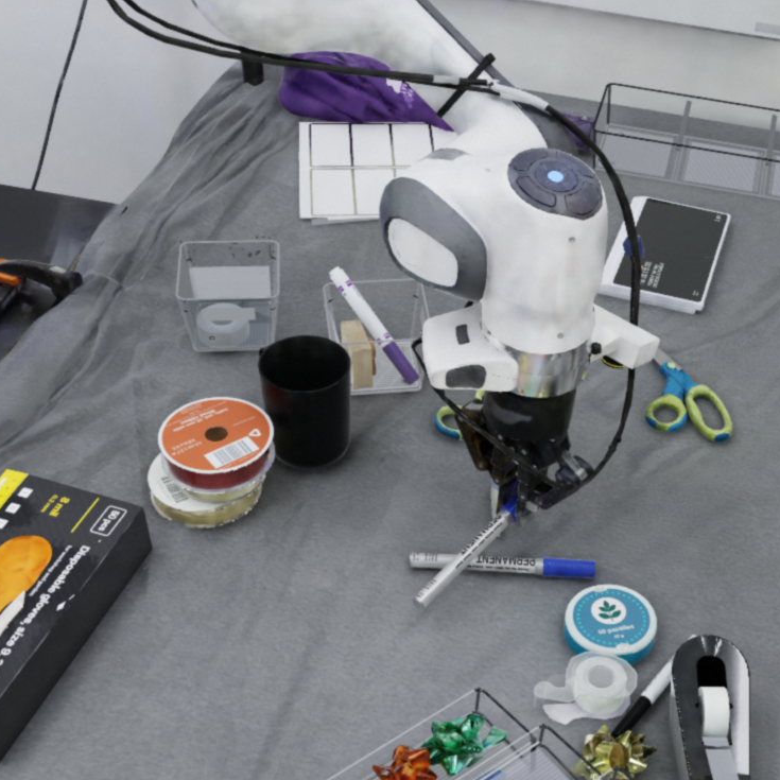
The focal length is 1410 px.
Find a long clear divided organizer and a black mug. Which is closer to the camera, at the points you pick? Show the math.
Long clear divided organizer: at (751, 176), depth ≈ 172.9 cm
Black mug: at (318, 427), depth ≈ 128.2 cm
Depths: 128.2 < 172.9
Closer to the camera: black mug
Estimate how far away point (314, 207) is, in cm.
164.1
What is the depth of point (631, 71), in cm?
185.6
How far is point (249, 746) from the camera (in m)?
1.10
